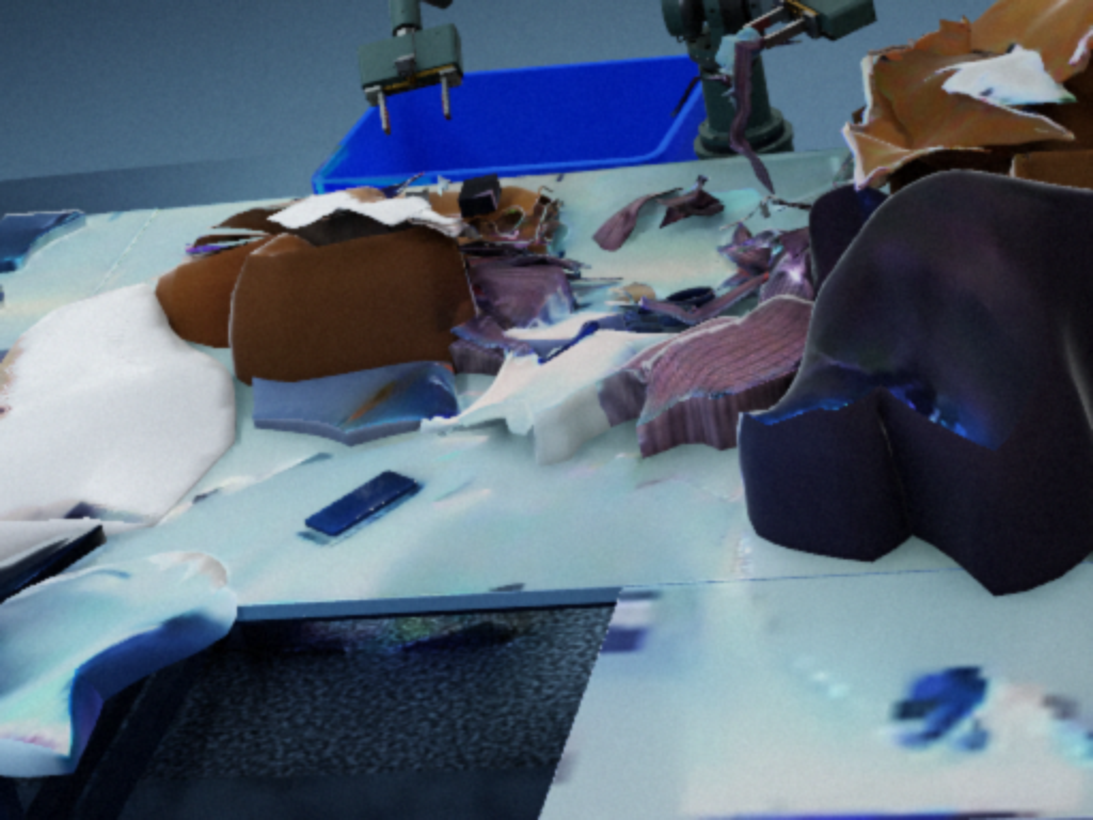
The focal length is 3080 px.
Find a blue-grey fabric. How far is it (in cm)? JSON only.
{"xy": [361, 396], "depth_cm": 409.7}
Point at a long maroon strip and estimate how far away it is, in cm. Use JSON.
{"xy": [739, 71], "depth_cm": 438.5}
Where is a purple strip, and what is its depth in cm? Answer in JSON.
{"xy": [611, 229], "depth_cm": 447.6}
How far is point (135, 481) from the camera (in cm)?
402.4
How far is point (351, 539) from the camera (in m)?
3.816
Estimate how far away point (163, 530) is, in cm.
393.3
